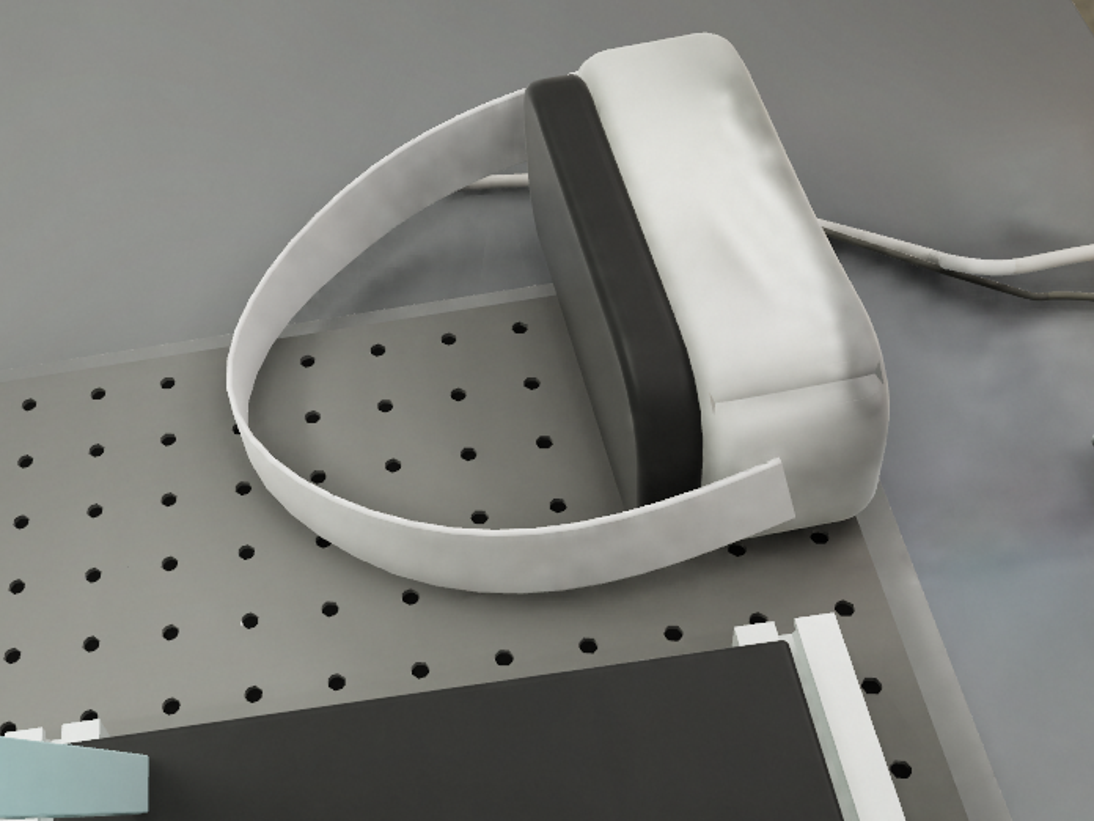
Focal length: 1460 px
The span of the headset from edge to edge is 185 mm.
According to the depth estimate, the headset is 434 mm from the camera.
